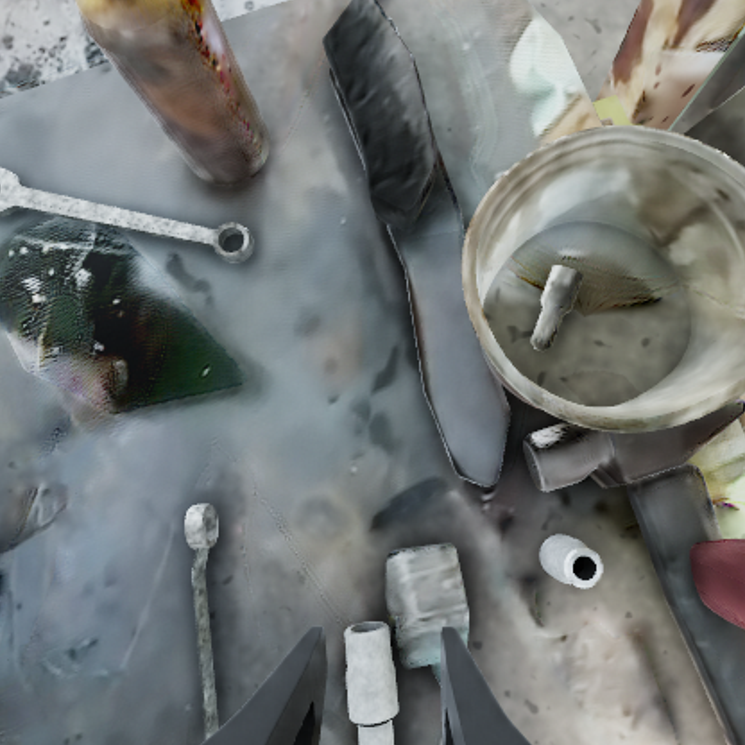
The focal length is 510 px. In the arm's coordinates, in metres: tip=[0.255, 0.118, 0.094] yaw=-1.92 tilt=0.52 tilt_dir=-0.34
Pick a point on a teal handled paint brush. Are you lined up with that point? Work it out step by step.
Teal handled paint brush: pixel (416, 616)
Where the gripper would land: (399, 561)
Gap right in the image ≈ 0.008 m
Gap up in the image ≈ -0.025 m
Image right, in the arm's axes = (cos(yaw), sin(yaw)) = (cos(-1.92), sin(-1.92)) = (-0.342, -0.940)
Image up, in the arm's axes = (-sin(yaw), cos(yaw)) = (0.940, -0.342)
Move = gap right × image right + gap up × image up = 0.008 × (-0.342, -0.940) + (-0.025) × (0.940, -0.342) = (-0.026, 0.001) m
Target = tip + move = (0.255, 0.118) + (-0.026, 0.001) = (0.229, 0.119) m
Length of the move = √((-0.026)² + 0.001²) = 0.026 m
Lined up (within 0.02 m)? 0.026 ≥ 0.02, so no
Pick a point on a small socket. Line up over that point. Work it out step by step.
Small socket: pixel (563, 548)
Where the gripper would land: (399, 561)
Gap right in the image ≈ 0.075 m
Gap up in the image ≈ 0.007 m
Image right, in the arm's axes = (cos(yaw), sin(yaw)) = (cos(-1.92), sin(-1.92)) = (-0.342, -0.940)
Image up, in the arm's axes = (-sin(yaw), cos(yaw)) = (0.940, -0.342)
Move = gap right × image right + gap up × image up = 0.075 × (-0.342, -0.940) + 0.007 × (0.940, -0.342) = (-0.019, -0.073) m
Target = tip + move = (0.255, 0.118) + (-0.019, -0.073) = (0.236, 0.045) m
Length of the move = √((-0.019)² + (-0.073)²) = 0.075 m
Already lined up (within 0.02 m)? 0.075 ≥ 0.02, so no
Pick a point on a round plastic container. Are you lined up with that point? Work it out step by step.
Round plastic container: pixel (679, 206)
Where the gripper would land: (399, 561)
Gap right in the image ≈ 0.111 m
Gap up in the image ≈ 0.143 m
Image right, in the arm's axes = (cos(yaw), sin(yaw)) = (cos(-1.92), sin(-1.92)) = (-0.342, -0.940)
Image up, in the arm's axes = (-sin(yaw), cos(yaw)) = (0.940, -0.342)
Move = gap right × image right + gap up × image up = 0.111 × (-0.342, -0.940) + 0.143 × (0.940, -0.342) = (0.096, -0.153) m
Target = tip + move = (0.255, 0.118) + (0.096, -0.153) = (0.351, -0.035) m
Length of the move = √(0.096² + (-0.153)²) = 0.181 m
Lined up (within 0.02 m)? 0.181 ≥ 0.02, so no
